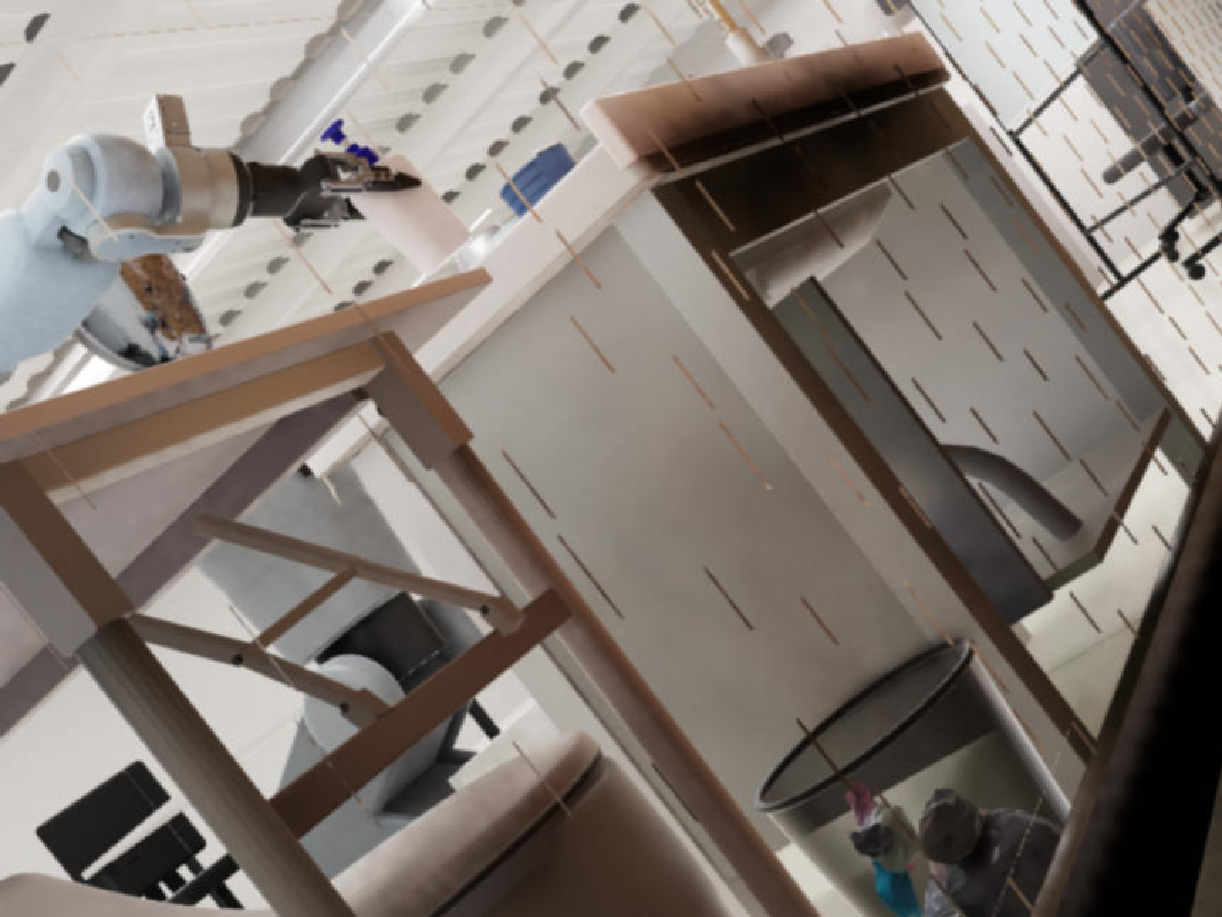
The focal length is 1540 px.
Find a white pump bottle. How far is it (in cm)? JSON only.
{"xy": [418, 236], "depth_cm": 152.3}
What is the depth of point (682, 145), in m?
1.380
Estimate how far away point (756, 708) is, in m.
1.480
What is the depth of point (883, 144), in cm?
184.3
